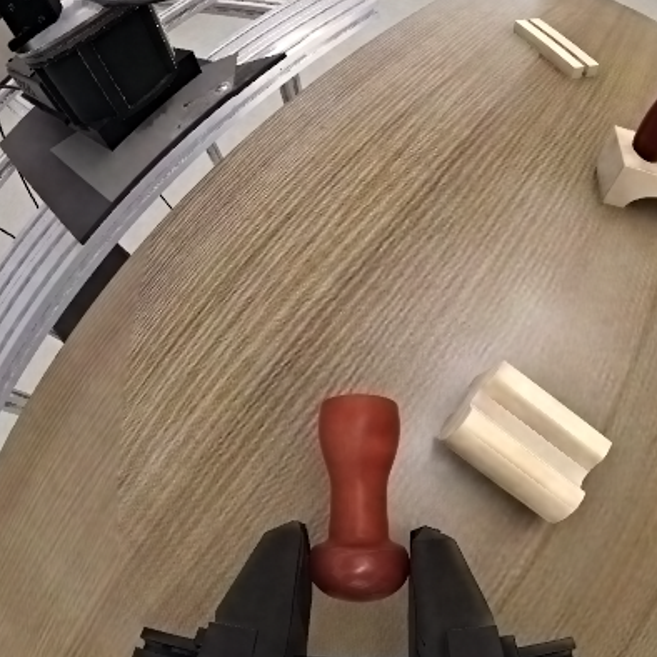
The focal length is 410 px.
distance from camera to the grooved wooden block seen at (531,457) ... 10.5 cm.
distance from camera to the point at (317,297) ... 17.3 cm.
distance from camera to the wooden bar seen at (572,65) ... 19.4 cm.
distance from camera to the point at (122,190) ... 21.2 cm.
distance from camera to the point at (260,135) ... 21.6 cm.
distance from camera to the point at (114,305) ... 19.1 cm.
